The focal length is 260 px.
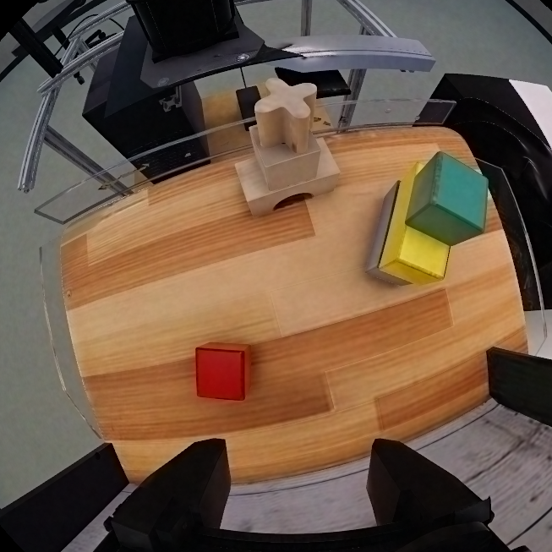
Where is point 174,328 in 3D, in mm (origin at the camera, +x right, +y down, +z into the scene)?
(-72, 36, 172)

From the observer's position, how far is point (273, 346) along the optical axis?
0.166 metres

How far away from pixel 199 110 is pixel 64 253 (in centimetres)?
54.8

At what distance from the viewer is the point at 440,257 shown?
11.0cm

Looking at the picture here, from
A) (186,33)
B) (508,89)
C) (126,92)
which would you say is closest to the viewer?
(186,33)

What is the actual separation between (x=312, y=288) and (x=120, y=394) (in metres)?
0.172

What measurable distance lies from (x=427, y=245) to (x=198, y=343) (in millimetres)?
153

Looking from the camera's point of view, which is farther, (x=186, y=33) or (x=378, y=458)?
(x=186, y=33)

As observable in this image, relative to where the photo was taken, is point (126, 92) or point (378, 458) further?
point (126, 92)

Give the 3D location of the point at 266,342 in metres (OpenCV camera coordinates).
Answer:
(-0.006, 0.044, 0.167)

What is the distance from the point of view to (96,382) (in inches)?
6.70

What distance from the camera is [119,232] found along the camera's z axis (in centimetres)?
18.4

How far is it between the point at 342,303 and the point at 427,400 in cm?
10.1

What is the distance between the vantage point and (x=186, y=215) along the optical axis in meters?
0.181

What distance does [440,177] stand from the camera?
8.5 centimetres

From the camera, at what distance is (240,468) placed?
156mm

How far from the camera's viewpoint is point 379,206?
174 millimetres
